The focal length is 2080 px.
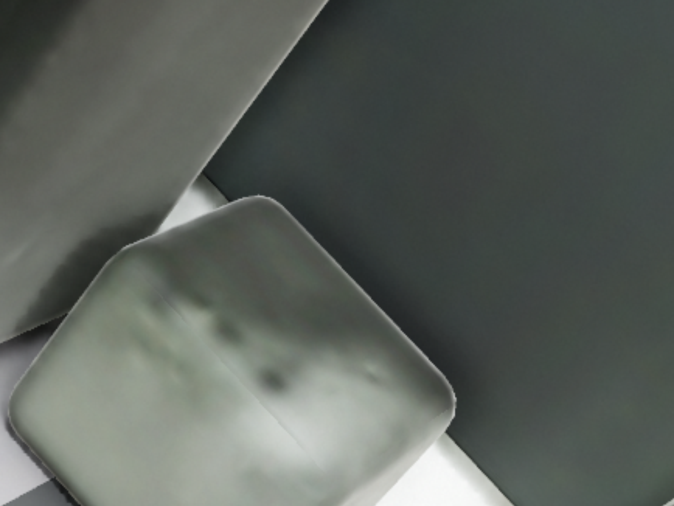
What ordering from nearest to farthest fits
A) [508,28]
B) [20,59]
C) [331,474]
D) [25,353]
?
[20,59], [331,474], [508,28], [25,353]

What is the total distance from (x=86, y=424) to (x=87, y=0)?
0.362 feet

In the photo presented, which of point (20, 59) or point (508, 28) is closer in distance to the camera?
point (20, 59)

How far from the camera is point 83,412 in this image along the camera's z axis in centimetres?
39.7

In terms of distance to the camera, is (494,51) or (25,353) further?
(25,353)

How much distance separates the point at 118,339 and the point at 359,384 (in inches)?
1.83

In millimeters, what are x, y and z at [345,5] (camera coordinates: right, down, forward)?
(2, -50, 418)

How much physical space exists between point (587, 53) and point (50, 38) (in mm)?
120

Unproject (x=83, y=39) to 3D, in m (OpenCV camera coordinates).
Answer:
(-0.039, -0.033, 0.324)

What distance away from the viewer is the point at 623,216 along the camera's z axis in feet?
1.308

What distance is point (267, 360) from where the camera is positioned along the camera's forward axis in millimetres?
385

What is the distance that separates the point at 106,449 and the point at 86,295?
0.030 metres

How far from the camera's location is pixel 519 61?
40.2 centimetres

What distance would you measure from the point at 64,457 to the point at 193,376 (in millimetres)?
37

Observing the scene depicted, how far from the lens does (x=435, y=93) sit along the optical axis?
1.353 feet

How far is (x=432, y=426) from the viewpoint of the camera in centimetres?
40.7

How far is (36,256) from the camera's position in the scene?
388 millimetres

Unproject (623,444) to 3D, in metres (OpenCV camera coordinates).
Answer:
(0.057, 0.038, 0.411)

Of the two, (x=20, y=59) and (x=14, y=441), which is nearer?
(x=20, y=59)

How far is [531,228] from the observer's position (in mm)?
409

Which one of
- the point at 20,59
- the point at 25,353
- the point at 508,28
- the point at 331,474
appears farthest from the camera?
the point at 25,353

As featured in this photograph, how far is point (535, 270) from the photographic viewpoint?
41.1 centimetres

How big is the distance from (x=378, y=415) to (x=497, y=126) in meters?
0.062
